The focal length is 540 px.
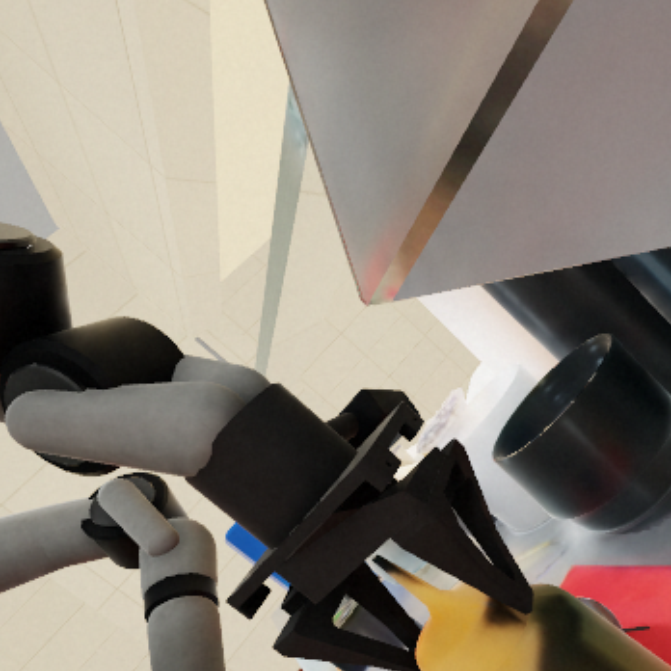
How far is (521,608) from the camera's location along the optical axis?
7.72 inches

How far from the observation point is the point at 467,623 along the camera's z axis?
0.656 feet

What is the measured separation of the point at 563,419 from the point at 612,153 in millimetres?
432

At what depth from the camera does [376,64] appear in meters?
0.149

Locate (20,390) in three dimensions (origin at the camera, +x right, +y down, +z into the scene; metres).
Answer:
(-0.113, 0.027, 0.232)

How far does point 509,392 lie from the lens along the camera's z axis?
0.727m

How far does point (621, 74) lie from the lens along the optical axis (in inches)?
4.37

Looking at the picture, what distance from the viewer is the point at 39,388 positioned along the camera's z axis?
0.751 feet

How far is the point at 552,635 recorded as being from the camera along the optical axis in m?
0.191

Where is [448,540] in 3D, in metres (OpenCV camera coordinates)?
(0.043, 0.076, 0.180)

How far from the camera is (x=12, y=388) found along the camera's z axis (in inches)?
9.19

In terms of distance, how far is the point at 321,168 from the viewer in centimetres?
20.5

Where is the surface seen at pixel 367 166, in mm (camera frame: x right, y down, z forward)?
(13, -43, 165)
